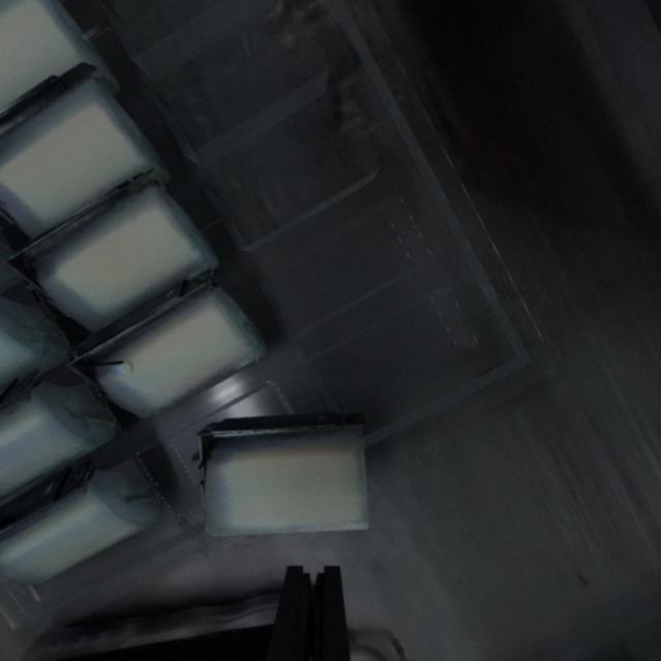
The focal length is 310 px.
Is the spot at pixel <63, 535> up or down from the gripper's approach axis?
down

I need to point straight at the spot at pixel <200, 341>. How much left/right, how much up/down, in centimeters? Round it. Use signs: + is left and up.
(5, 6)

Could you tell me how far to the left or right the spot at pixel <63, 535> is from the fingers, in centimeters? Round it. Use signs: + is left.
12

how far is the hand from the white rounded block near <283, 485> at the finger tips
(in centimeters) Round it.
4

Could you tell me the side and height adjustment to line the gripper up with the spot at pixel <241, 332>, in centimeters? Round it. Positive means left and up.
(4, 6)

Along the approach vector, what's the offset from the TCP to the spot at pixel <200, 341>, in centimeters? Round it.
6

